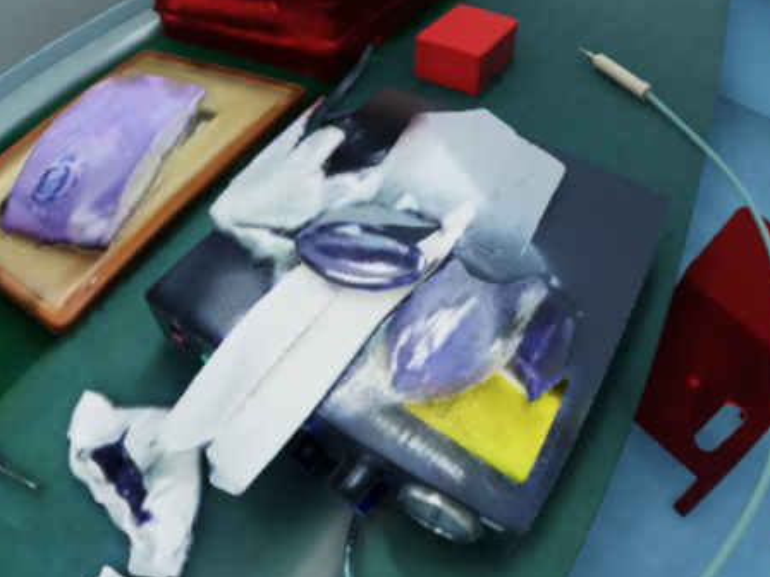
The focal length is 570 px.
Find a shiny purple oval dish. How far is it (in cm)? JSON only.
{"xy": [382, 255], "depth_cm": 30.6}
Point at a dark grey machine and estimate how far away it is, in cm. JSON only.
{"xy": [513, 443], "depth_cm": 24.1}
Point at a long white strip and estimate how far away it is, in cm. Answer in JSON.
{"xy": [236, 428], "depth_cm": 24.5}
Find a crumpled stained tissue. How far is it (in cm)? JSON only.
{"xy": [134, 481], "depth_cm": 27.2}
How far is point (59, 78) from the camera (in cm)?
56.3
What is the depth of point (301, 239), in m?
0.310
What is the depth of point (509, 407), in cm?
25.3
